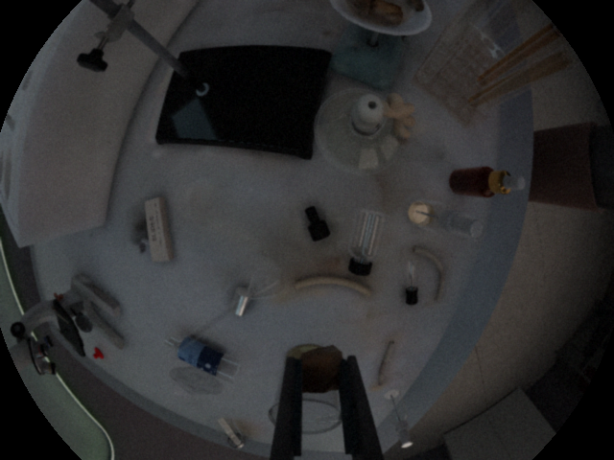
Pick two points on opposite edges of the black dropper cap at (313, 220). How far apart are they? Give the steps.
Actual span ≈ 3.3 cm
Edge pixels: (308, 207), (322, 238)
Span in the image = √((322 − 308)² + (238 − 207)²) = 34 px
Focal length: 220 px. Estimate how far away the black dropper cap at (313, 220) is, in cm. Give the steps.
Distance from the camera = focal length × actual span / span in the image = 220 × 3.3 / 34 = 21.4 cm
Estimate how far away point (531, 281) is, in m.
0.984
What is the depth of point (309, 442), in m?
0.310
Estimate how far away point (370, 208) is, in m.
0.221
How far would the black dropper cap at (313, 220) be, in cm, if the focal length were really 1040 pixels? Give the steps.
Distance from the camera = focal length × actual span / span in the image = 1040 × 3.3 / 34 = 100.9 cm
